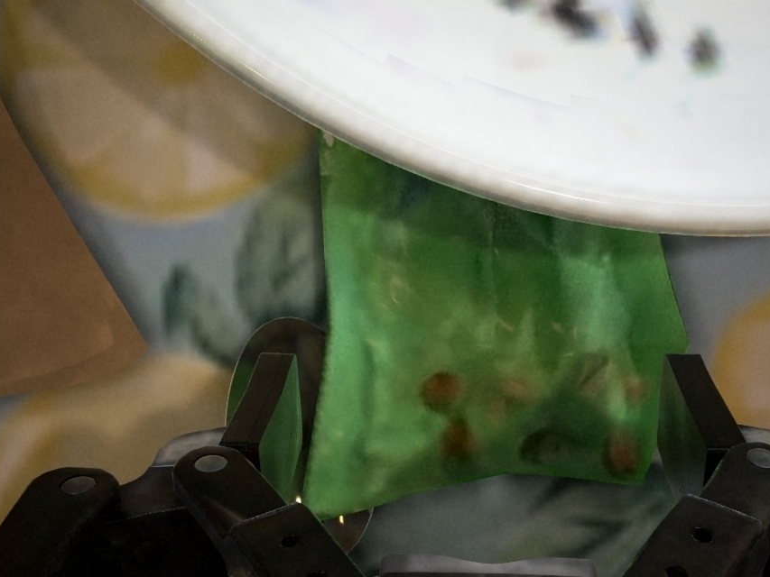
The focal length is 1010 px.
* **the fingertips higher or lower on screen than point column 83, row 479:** higher
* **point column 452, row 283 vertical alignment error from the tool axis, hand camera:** up 1.1 cm
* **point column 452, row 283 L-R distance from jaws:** left 0.6 cm
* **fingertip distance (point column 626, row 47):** 7.5 cm
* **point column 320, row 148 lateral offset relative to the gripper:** left 3.6 cm
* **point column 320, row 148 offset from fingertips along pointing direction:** 3.7 cm
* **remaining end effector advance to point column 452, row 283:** 2.6 cm
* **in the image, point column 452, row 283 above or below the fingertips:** above
